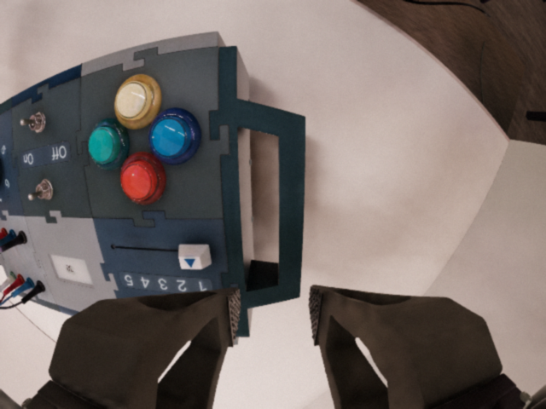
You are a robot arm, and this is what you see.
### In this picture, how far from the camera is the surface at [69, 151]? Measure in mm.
128 mm

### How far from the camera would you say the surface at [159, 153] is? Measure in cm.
12.4 cm

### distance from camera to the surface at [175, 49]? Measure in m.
0.113 m

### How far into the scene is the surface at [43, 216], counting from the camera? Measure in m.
0.143 m

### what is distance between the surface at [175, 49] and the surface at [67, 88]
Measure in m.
0.088 m

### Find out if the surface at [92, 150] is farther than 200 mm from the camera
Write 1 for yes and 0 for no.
0

